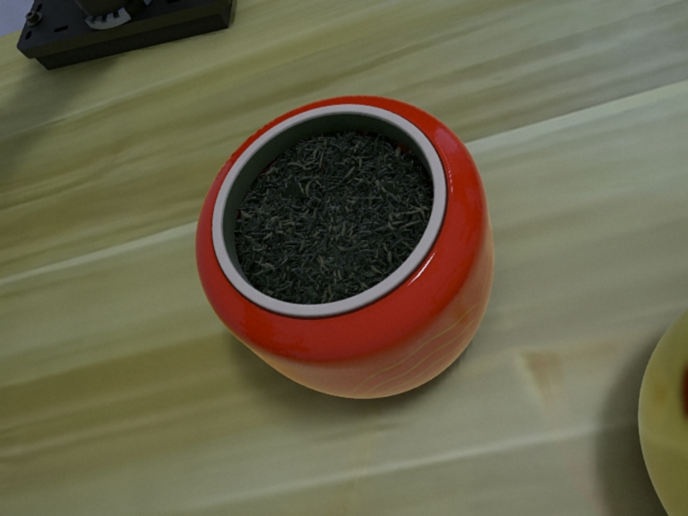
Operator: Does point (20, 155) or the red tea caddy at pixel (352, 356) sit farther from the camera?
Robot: That's point (20, 155).
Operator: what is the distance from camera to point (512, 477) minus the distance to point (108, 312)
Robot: -9.9 cm.
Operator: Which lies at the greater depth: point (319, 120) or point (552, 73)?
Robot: Point (552, 73) is the more distant one.
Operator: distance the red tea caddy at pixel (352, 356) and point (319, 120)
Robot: About 10.4 cm apart.
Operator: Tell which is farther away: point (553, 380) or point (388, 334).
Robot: Probably point (553, 380).
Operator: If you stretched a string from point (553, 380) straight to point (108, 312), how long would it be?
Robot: Roughly 26.6 cm.
